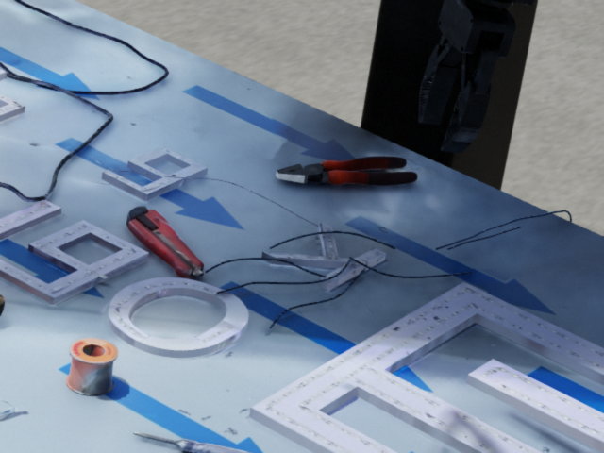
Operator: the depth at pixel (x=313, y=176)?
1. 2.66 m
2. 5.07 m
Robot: 1
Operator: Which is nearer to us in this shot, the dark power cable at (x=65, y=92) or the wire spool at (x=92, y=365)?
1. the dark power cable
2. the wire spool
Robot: 2
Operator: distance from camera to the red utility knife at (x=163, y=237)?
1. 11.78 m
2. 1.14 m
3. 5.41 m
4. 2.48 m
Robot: 4
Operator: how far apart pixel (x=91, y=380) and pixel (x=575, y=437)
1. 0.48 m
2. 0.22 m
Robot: 1
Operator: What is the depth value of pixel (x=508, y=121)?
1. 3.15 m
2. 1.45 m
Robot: 1
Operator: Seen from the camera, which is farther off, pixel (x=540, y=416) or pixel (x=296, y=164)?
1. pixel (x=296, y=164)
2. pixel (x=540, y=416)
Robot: 1
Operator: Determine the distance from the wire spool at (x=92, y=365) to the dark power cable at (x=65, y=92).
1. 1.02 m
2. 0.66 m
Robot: 2
